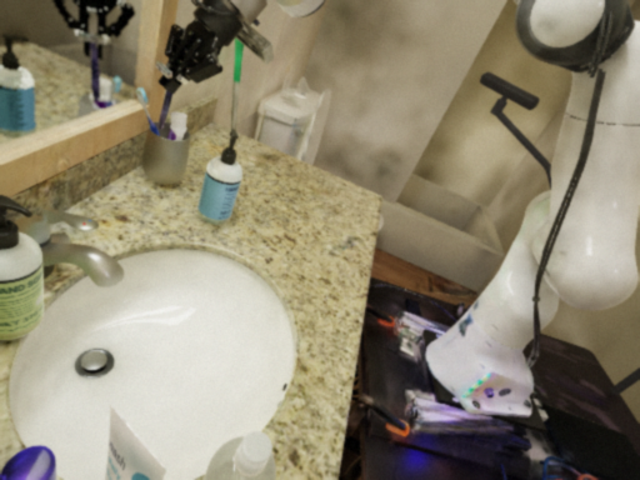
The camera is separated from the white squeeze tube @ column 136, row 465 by 10.8 in.
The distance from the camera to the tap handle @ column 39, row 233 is 20.3 in.
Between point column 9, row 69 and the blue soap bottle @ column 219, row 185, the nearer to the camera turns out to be point column 9, row 69.
